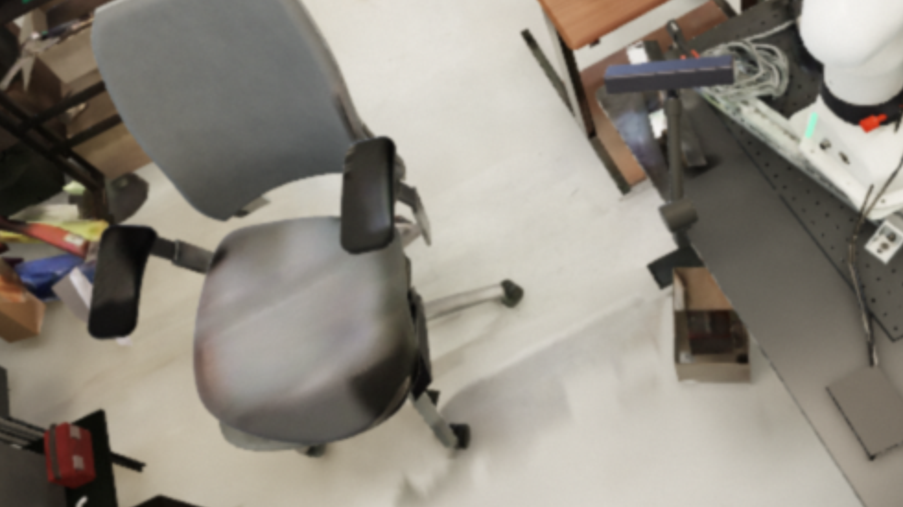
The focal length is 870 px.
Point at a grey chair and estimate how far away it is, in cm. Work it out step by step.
Location: (301, 323)
Opposite edges: (92, 30), (388, 419)
Size in the image = √((388 − 92)² + (419 − 30)²) = 489 px
Actual size ≈ 90.5 cm
Distance from the camera = focal length × actual size ÷ size in the image = 870 × 90.5 ÷ 489 = 161.0 cm
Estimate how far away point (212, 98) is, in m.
1.698
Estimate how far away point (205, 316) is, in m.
1.812
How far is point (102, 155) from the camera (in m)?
2.753
